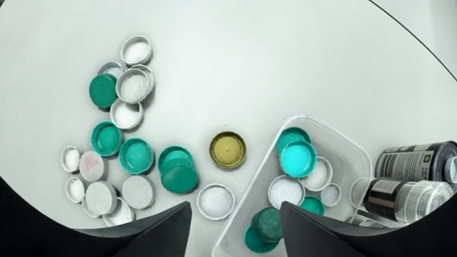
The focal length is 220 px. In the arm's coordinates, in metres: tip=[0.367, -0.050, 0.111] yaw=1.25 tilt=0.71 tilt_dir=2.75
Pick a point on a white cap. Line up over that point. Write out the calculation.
White cap: pixel (140, 44)
Going straight down, the gripper lands at: (228, 183)
Offset right in the image ≈ -0.115 m
Offset up in the image ≈ 0.172 m
Image right, in the arm's axes = (cos(yaw), sin(yaw)) = (cos(1.25), sin(1.25)) = (0.315, 0.949)
Image up, in the arm's axes = (-sin(yaw), cos(yaw)) = (-0.949, 0.315)
Move = offset right * image right + offset up * image up = -0.115 * (0.315, 0.949) + 0.172 * (-0.949, 0.315) = (-0.199, -0.055) m
Goal = tip + move = (0.367, -0.050) + (-0.199, -0.055) = (0.168, -0.105) m
Distance to move = sqrt((-0.199)^2 + (-0.055)^2) = 0.206 m
Lined up already (within 0.02 m)? 0.206 >= 0.02, so no
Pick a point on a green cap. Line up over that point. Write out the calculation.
Green cap: pixel (179, 174)
Going straight down, the gripper lands at: (228, 183)
Offset right in the image ≈ -0.051 m
Offset up in the image ≈ 0.011 m
Image right, in the arm's axes = (cos(yaw), sin(yaw)) = (cos(1.25), sin(1.25)) = (0.315, 0.949)
Image up, in the arm's axes = (-sin(yaw), cos(yaw)) = (-0.949, 0.315)
Move = offset right * image right + offset up * image up = -0.051 * (0.315, 0.949) + 0.011 * (-0.949, 0.315) = (-0.027, -0.045) m
Goal = tip + move = (0.367, -0.050) + (-0.027, -0.045) = (0.340, -0.095) m
Distance to move = sqrt((-0.027)^2 + (-0.045)^2) = 0.052 m
Lined up already (within 0.02 m)? 0.052 >= 0.02, so no
